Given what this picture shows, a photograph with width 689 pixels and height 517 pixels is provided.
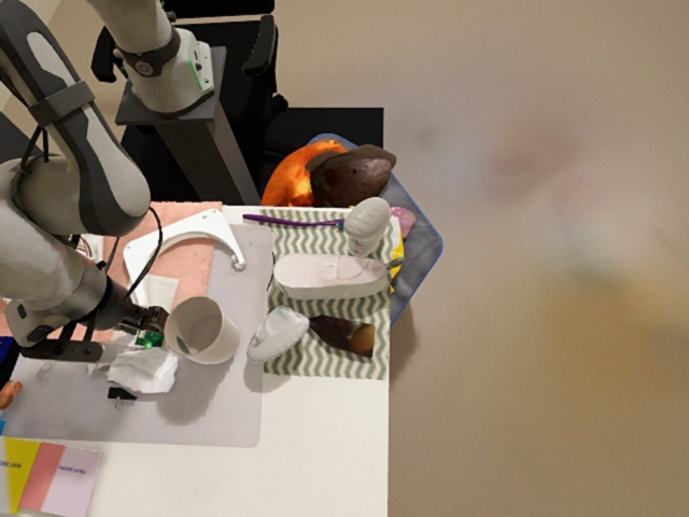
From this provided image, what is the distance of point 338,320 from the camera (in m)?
0.734

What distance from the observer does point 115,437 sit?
68.2 centimetres

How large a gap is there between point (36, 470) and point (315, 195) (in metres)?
0.846

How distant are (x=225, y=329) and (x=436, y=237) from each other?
2.356 feet

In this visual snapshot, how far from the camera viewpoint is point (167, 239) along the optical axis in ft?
2.639

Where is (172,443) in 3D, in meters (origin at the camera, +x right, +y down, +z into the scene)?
(-0.271, 0.291, 0.675)

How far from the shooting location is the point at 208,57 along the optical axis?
1005 mm

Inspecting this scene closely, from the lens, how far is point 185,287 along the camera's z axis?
78.8 cm

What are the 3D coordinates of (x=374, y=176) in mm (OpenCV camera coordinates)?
(85, -237, 1231)

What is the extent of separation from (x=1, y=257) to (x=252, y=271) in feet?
1.316

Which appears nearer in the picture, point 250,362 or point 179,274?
point 250,362

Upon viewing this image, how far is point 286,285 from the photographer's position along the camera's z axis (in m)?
0.714

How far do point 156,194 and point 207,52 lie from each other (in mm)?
930

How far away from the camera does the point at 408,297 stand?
112.4 centimetres

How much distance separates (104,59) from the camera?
1253 millimetres

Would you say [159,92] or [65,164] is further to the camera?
[159,92]
